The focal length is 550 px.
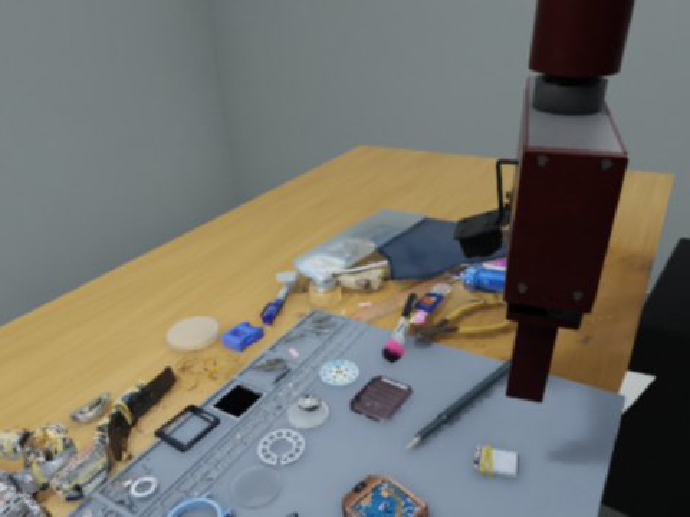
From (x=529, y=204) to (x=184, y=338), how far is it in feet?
1.36

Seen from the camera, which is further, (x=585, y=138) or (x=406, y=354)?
(x=406, y=354)

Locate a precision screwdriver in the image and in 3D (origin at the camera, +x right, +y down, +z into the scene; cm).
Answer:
(424,434), at (6.2, 13.6, 42.7)

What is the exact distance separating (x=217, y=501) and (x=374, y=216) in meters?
0.46

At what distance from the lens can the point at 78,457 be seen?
411mm

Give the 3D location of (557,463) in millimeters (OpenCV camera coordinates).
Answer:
(154, 149, 403)

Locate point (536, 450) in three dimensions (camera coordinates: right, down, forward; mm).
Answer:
(144, 144, 415)

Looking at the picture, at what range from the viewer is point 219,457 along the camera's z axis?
42.9 centimetres

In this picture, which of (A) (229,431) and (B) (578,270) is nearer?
(B) (578,270)

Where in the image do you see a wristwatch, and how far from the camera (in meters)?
(89, 471), 0.407 meters

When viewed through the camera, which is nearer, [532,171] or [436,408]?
[532,171]

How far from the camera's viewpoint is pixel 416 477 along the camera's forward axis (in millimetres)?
400

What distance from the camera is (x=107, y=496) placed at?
0.40 meters

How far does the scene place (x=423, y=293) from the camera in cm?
63.4

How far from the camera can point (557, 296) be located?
0.28 m

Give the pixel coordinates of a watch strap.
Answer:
(118, 418)

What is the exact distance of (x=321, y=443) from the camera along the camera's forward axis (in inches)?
17.16

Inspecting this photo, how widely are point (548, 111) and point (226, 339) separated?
0.39 metres

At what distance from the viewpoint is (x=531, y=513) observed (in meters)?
0.37

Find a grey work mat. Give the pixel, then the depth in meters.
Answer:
(574, 461), 0.403 meters

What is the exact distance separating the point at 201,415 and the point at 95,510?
0.10 meters
